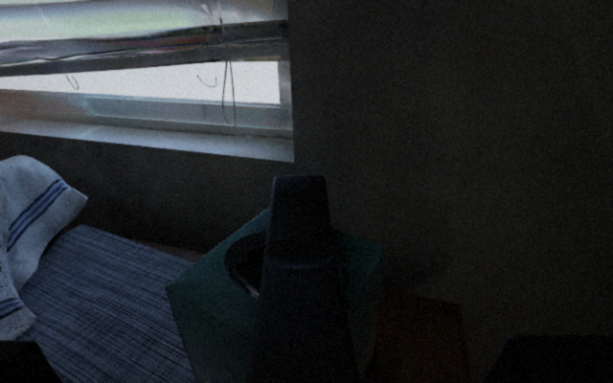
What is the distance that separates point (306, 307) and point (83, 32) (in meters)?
0.54

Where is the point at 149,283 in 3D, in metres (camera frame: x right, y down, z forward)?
(-0.188, 0.111, 0.377)

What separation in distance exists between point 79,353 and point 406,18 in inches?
17.66

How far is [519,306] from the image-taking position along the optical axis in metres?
0.41

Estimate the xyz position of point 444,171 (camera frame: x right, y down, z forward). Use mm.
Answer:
(158, -22, 358)

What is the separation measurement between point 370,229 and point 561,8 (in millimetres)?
292

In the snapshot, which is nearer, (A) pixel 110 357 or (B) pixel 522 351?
(B) pixel 522 351

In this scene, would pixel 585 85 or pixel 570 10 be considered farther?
pixel 585 85

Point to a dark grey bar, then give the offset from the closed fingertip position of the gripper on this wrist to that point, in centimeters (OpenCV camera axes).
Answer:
(307, 330), offset (0.9, -2.5, 0.2)

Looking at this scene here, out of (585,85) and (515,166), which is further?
(515,166)

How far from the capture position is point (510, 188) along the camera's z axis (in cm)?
34.6

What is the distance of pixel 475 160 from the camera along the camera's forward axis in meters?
0.34

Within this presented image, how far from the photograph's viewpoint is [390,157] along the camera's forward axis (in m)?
0.37

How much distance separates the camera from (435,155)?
0.35 metres

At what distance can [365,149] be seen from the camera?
374 millimetres

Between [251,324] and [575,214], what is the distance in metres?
0.36

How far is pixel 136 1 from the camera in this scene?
0.40 metres

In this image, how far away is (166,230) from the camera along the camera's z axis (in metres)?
0.56
